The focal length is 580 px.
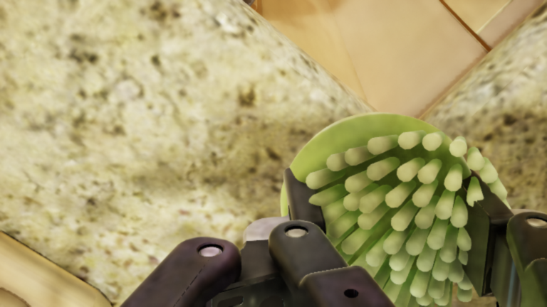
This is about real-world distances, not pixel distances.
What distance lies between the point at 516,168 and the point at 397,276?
14.6 centimetres

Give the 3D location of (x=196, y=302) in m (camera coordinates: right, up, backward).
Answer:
(-0.014, -0.027, -0.104)

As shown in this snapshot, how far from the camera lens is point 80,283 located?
0.289m

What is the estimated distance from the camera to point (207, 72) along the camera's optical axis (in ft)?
0.779

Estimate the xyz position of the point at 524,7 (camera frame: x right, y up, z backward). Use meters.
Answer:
(0.139, 0.081, -0.322)

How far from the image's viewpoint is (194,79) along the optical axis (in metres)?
0.239

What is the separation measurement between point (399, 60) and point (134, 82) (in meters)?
0.226

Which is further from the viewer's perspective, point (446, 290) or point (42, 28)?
point (42, 28)

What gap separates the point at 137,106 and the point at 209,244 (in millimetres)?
134

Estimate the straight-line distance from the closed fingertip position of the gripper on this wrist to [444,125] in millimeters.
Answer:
107

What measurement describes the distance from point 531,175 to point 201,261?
206 millimetres

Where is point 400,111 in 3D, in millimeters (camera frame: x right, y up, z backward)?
(80, 26, -366)

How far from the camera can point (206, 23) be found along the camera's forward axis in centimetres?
22.7

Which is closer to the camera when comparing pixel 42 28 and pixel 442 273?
pixel 442 273

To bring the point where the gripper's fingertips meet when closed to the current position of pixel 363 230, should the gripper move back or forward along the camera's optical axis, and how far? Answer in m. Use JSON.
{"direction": "back", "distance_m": 0.024}

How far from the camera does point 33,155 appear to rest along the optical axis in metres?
0.255

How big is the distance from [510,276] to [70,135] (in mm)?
189

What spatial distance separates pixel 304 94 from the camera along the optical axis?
245mm

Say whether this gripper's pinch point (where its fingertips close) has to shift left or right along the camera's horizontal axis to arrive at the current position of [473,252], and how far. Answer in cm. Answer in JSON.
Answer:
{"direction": "right", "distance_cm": 2.0}

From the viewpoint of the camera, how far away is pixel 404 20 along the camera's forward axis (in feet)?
1.445

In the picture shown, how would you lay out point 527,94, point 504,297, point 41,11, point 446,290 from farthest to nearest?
point 527,94 → point 41,11 → point 446,290 → point 504,297

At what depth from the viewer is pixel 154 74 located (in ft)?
0.778

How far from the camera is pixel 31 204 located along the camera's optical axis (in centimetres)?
26.8

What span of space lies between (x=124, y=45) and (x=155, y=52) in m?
0.012

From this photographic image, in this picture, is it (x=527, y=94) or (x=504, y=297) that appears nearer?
(x=504, y=297)

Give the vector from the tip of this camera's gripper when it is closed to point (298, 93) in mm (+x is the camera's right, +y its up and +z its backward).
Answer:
(-19, 37, -72)

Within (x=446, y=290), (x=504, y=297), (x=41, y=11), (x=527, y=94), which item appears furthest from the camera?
(x=527, y=94)
